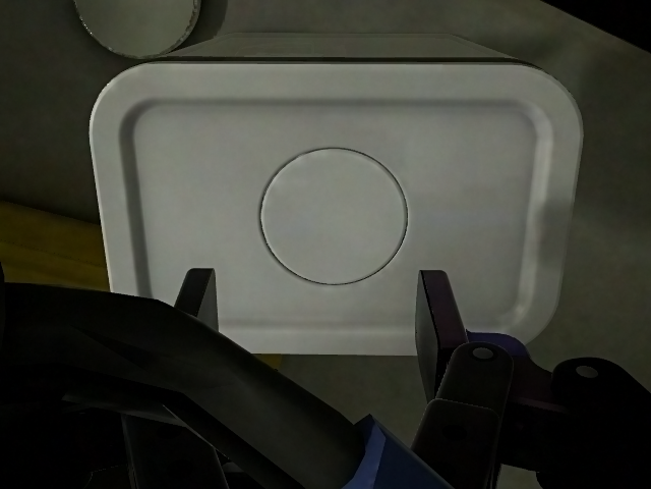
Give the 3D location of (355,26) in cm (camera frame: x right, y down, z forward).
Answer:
(1.6, -11.5, 37.1)

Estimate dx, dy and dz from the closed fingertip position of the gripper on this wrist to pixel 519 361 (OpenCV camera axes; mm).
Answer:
(41, 9, -42)

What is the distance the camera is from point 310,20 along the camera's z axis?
0.370 metres

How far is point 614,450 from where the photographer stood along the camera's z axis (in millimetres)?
135

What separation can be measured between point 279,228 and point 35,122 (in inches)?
8.66

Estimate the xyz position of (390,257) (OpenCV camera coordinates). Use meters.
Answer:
(0.023, 0.004, 0.248)

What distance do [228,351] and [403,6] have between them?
35.8cm

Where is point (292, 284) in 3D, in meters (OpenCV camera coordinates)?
(-0.012, 0.015, 0.254)

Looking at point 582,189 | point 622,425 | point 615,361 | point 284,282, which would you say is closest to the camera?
point 622,425

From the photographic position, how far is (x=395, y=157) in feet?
0.767

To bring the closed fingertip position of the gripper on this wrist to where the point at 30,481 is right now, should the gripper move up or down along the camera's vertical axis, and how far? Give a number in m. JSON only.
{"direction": "down", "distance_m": 0.031}

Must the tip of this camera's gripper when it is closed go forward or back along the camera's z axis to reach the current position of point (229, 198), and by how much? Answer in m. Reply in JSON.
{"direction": "forward", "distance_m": 0.056}

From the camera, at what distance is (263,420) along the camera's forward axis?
0.109 ft

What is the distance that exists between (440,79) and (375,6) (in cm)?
16.3

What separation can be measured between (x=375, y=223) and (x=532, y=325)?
6.9 centimetres

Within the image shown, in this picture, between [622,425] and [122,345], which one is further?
[622,425]

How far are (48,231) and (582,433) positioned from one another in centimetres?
33.3

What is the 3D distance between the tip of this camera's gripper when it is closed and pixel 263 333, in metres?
0.079

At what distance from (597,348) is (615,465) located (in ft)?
1.091

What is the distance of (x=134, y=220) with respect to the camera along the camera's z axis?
24.3 centimetres

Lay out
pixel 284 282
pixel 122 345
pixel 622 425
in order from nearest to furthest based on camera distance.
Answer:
1. pixel 122 345
2. pixel 622 425
3. pixel 284 282

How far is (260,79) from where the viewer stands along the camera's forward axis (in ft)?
0.727

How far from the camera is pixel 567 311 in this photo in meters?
0.435

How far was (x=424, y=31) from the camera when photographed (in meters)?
0.370

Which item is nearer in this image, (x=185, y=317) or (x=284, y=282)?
(x=185, y=317)

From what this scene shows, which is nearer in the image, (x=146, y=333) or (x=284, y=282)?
(x=146, y=333)

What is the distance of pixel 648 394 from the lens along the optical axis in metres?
0.124
